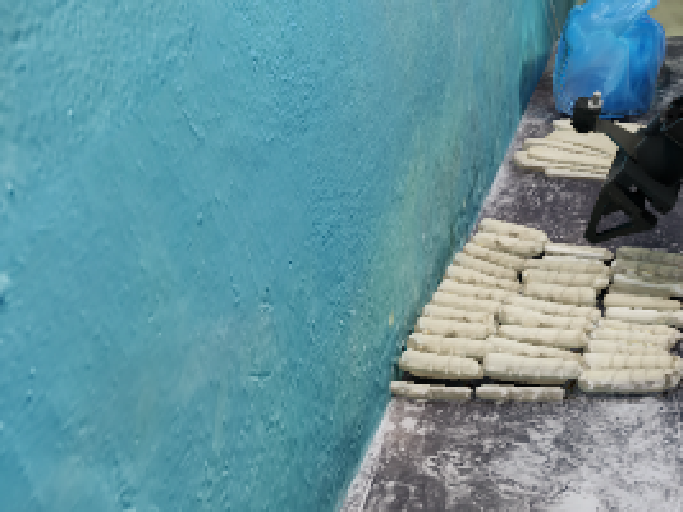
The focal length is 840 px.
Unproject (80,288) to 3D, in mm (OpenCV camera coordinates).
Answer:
(-134, 17, 433)

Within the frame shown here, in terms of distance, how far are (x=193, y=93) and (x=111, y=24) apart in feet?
0.26

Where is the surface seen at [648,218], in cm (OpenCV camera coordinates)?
(31.4, -3.7, 86.1)

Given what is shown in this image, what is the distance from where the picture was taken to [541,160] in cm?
122.7

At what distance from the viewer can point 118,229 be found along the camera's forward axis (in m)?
0.46

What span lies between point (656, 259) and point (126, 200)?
27.70 inches

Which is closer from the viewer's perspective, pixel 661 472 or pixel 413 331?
pixel 661 472

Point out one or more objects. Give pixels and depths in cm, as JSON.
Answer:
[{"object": "blue plastic bag", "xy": [630, 42], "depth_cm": 128.2}, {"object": "dough roll", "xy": [515, 367], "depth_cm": 83.5}]

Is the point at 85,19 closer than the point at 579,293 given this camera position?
Yes

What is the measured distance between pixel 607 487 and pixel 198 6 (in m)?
0.52

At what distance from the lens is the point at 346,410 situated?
2.544 ft

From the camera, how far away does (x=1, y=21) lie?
1.254 feet

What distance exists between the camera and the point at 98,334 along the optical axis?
1.465 feet

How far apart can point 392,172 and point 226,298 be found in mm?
326

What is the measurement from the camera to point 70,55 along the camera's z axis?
42.3 cm

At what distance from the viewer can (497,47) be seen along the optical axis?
120.4 cm

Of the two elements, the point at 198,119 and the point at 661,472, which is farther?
the point at 661,472

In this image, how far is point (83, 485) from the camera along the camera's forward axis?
43.8 cm
